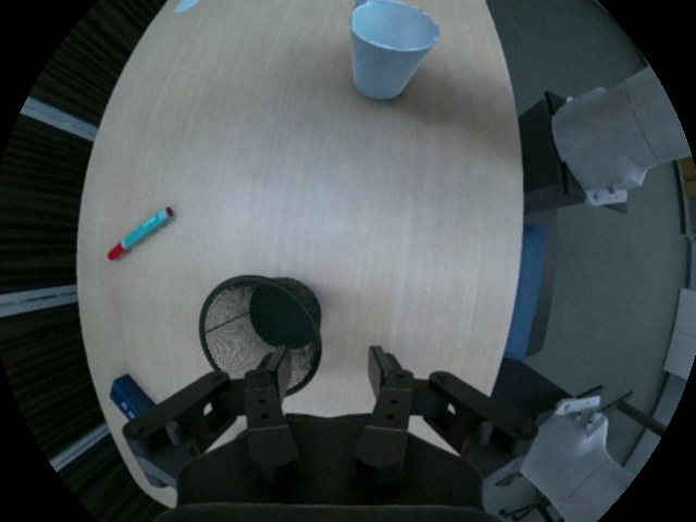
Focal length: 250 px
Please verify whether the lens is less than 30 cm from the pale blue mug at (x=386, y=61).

Yep.

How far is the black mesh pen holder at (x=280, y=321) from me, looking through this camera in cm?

25.3 cm.

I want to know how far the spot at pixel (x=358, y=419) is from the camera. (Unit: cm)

7.3 cm.

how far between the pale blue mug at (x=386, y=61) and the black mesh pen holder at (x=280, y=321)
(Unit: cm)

27.3 cm.

